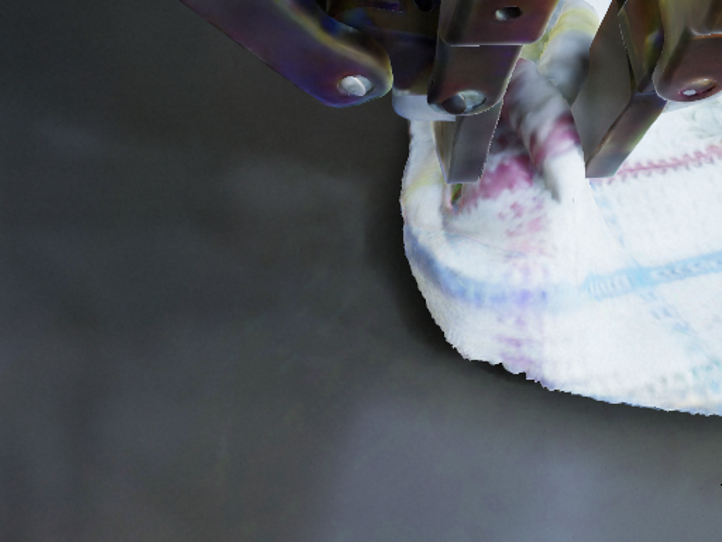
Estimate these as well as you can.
(1) Quick one: depth of point (591, 357) in inches? Reply in plain English.
Solution: 6.8 inches.
(2) Along the viewing direction, how far away is point (66, 531) in inches? Reply in plain English.
Solution: The camera is 6.7 inches from point (66, 531).
(3) Let me know the depth of point (119, 349). Give it in inches. Reply in plain English.
Solution: It's 7.2 inches away.
(4) Estimate, in the real 3D scene, the distance from point (591, 357) to point (66, 531). Give it in inches. Reply in plain English.
Solution: Approximately 4.9 inches.
(5) What's the distance from my viewpoint to point (258, 402) in inches? Reply in plain English.
Solution: Maybe 7.2 inches.
(6) Measure the straight-line distance from point (119, 349) to point (622, 225). Give it in inches. Reply in plain English.
Solution: approx 5.1 inches
(7) What's the z-distance of point (258, 130) from the camera in inches? Reply in plain English.
Solution: Approximately 8.1 inches.
